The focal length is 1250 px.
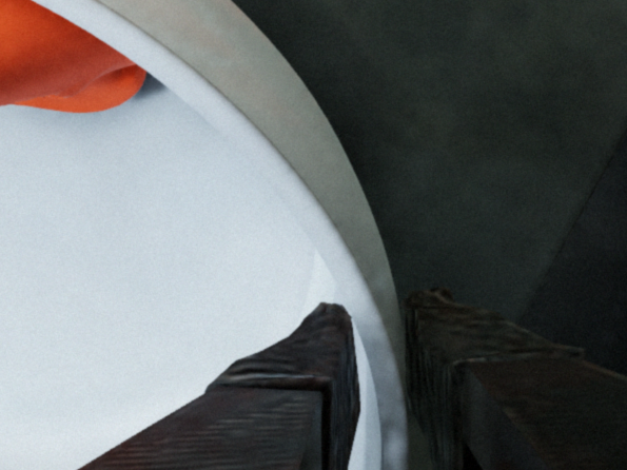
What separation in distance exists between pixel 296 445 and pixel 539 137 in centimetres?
8.9

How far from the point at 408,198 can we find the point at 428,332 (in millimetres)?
58

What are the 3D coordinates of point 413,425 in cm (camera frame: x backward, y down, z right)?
(-20.7, 3.2, 1.7)

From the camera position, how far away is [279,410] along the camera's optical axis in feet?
0.37

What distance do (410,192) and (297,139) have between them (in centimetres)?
6.9

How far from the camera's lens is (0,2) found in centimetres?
11.6

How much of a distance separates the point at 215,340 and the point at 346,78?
0.04 meters

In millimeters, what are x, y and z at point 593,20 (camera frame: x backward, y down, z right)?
(-168, -29, 38)

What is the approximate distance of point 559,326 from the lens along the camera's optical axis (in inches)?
7.78

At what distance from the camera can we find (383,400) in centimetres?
12.4

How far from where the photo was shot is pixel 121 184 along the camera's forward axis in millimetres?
175

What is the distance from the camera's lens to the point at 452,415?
12.2cm

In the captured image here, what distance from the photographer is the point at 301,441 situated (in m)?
0.10

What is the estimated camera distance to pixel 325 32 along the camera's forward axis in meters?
0.17

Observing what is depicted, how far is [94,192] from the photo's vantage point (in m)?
0.18

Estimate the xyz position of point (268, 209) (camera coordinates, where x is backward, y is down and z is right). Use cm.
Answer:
(-17.5, -0.4, -0.6)
